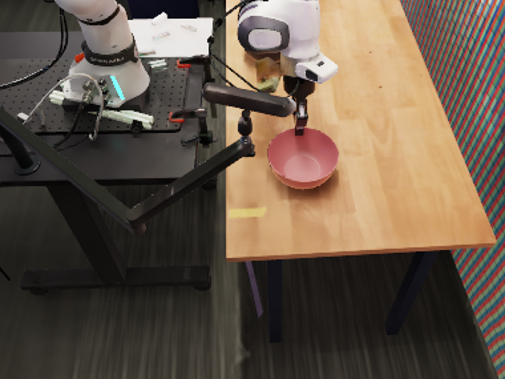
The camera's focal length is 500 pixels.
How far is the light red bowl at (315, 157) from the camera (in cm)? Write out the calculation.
Real size ≈ 16.8 cm
Edges: (268, 158), (338, 158)
Apparent size = 338 - 268 = 70 px
Depth = focal length * real size / apparent size = 500 * 16.8 / 70 = 120.0 cm
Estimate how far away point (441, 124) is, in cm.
134.2
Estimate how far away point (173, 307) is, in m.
1.773
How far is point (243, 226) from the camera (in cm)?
113.4
